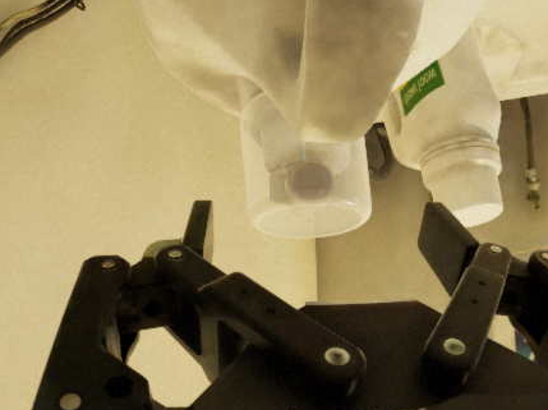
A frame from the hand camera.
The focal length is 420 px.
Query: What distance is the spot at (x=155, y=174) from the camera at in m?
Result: The depth is 0.373 meters.
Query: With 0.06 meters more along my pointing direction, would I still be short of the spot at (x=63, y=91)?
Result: Yes.
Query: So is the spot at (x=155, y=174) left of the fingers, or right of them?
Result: Left, as far as I can tell.
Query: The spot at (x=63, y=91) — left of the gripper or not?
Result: Yes.
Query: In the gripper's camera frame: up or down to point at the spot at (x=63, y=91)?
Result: Camera frame says up.
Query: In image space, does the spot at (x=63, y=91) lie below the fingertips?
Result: No.
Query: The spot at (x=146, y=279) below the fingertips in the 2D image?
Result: Yes.
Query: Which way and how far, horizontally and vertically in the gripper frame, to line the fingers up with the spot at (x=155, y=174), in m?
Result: It's 0.112 meters left and 0.059 meters down in the gripper's frame.
